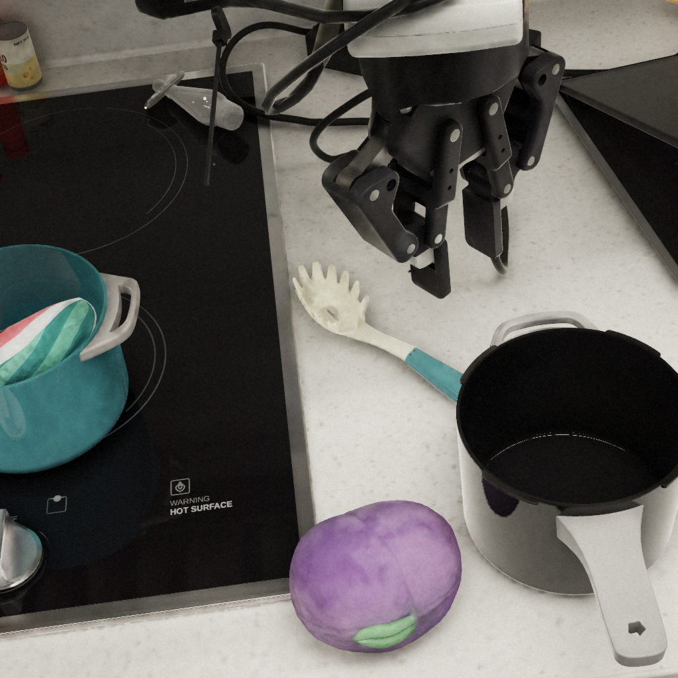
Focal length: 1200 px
<question>How much distance separates the camera from the black cable at (300,118), in inches? Digits only.</question>
<answer>35.0</answer>
<question>How much distance separates the camera from the cream pasta fork at (445,377), in inches? Digits only.</question>
<answer>27.3</answer>
<question>How much distance separates the camera from point (304,26), in inches? Digits only.</question>
<answer>39.1</answer>
<question>How much distance separates the camera from the black pot at (535,402), in inches? Digits only.</question>
<answer>25.6</answer>
<question>How much distance separates the camera from the purple eggplant plush at (362,556), in inches? Digits only.</question>
<answer>21.6</answer>
<question>How much distance separates the camera from the small food container at (20,58), in inches? Digits only.</question>
<answer>37.2</answer>
